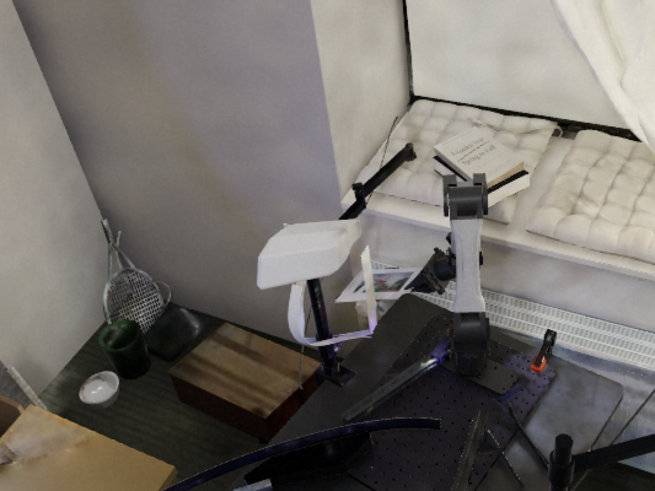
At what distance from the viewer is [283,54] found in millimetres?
2072

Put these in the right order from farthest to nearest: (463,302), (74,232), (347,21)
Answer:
(74,232)
(347,21)
(463,302)

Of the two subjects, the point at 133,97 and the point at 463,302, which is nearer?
the point at 463,302

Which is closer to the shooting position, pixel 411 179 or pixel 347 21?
pixel 347 21

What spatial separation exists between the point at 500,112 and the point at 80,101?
4.250 feet

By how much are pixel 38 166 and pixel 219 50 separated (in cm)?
86.4

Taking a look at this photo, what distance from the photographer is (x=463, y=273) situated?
1720 mm

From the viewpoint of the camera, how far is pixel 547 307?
7.215 feet

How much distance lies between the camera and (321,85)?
2081 mm

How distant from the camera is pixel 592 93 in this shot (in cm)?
225.1

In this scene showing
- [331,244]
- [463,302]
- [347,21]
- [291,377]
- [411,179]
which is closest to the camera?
[331,244]

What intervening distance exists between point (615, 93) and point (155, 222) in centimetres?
158.2

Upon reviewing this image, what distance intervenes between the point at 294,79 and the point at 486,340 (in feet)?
2.716

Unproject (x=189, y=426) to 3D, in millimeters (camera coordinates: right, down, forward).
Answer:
(-456, 600, 2736)

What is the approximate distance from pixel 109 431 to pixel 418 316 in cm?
131.9

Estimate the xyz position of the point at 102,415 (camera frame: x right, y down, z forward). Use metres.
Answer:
(-0.768, 0.582, 2.817)

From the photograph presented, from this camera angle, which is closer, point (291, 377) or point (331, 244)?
point (331, 244)

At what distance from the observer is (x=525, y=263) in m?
2.154

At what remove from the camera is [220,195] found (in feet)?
8.461

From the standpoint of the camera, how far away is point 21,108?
8.377 ft

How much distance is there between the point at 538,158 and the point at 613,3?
1.633 ft

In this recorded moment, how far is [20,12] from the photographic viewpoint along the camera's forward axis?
244.9 centimetres

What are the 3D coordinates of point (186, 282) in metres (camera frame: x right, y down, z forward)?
(-0.517, 0.137, 3.026)
